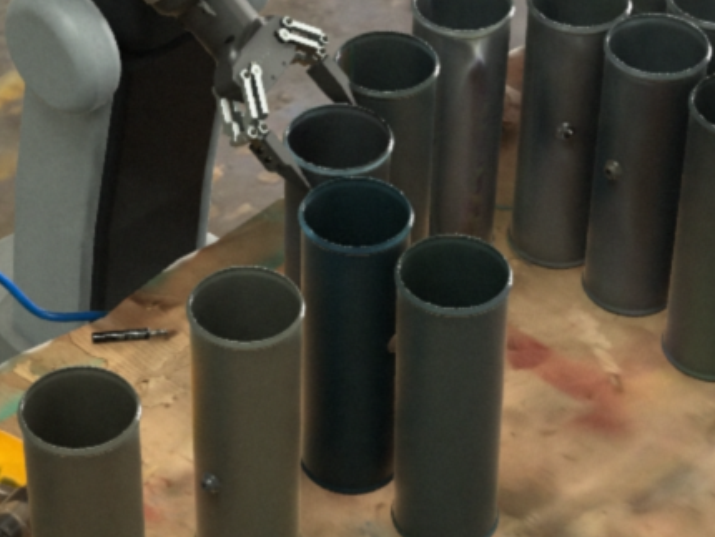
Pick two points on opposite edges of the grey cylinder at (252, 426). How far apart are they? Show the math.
Physical size ~ 8.2 cm
Edges: (193, 426), (300, 426)
Apparent size = 300 - 193 = 107 px
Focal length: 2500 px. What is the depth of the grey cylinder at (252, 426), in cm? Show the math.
Depth = focal length * physical size / apparent size = 2500 * 8.2 / 107 = 191.6 cm
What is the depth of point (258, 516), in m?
1.954
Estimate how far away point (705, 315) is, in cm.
212.5
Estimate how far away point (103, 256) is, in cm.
279.4
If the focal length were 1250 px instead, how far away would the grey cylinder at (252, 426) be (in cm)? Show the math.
Depth = focal length * physical size / apparent size = 1250 * 8.2 / 107 = 95.8 cm
